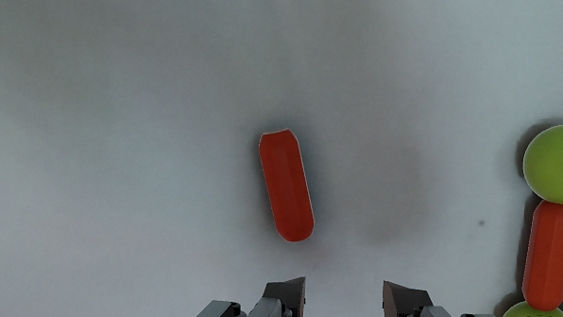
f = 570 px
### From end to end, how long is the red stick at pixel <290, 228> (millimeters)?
51 mm.

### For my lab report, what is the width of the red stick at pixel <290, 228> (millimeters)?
18 mm.

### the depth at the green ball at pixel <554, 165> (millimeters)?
236 mm.

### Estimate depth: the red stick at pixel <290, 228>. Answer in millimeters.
257 mm.

